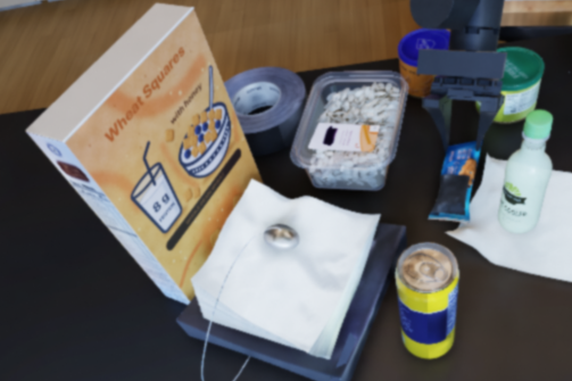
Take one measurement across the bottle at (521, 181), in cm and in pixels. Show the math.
Real span ≈ 4.5 cm
Edges: (503, 178), (546, 185)
Span in the image = √((546 - 503)² + (185 - 178)²) = 44 px
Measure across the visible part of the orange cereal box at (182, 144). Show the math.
Real span ≈ 19.9 cm
Edges: (97, 217), (230, 103)
Span in the image = √((230 - 97)² + (217 - 103)²) = 175 px
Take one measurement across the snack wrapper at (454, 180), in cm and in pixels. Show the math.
Real span ≈ 4.3 cm
Edges: (440, 178), (473, 183)
Span in the image = √((473 - 440)² + (183 - 178)²) = 33 px
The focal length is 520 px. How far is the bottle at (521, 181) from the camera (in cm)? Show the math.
Distance from the camera = focal length × real span / span in the image = 520 × 4.5 / 44 = 53.2 cm
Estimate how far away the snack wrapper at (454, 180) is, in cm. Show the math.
Distance from the camera = focal length × real span / span in the image = 520 × 4.3 / 33 = 67.8 cm
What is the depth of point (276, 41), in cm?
223.5
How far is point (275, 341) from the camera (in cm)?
57.2
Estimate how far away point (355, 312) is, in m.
0.58
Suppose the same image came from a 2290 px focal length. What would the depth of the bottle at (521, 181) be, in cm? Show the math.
Distance from the camera = focal length × real span / span in the image = 2290 × 4.5 / 44 = 234.2 cm
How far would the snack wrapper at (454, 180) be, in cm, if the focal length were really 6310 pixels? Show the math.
Distance from the camera = focal length × real span / span in the image = 6310 × 4.3 / 33 = 822.2 cm
